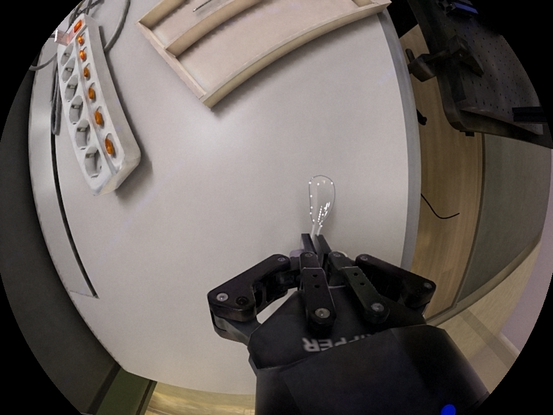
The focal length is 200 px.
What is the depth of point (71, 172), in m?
0.19
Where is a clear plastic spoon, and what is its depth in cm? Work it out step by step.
Location: (322, 200)
Endpoints: (310, 210), (332, 209)
Size in pixels = sqrt((332 - 310)^2 + (210 - 209)^2) = 22 px
True size: about 1.8 cm
Distance from the camera = focal length * true size / size in pixels = 200 * 1.8 / 22 = 16.4 cm
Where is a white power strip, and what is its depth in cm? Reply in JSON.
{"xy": [99, 130], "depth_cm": 14.6}
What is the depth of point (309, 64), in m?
0.18
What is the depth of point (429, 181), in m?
0.95
